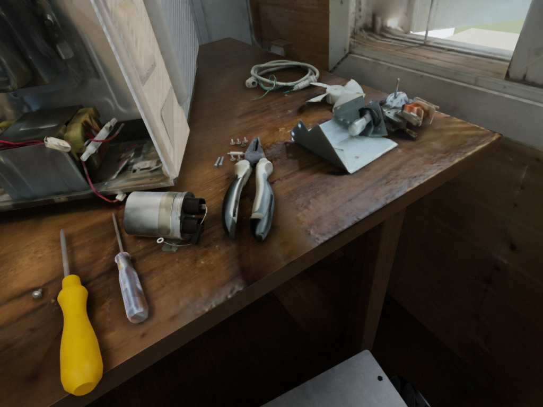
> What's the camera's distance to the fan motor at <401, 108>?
47.4 centimetres
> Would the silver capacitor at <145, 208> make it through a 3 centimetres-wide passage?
no
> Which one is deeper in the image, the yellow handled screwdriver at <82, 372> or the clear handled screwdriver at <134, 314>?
the clear handled screwdriver
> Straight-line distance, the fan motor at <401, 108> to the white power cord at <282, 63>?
33.9 centimetres
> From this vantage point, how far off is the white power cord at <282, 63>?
70.9 centimetres
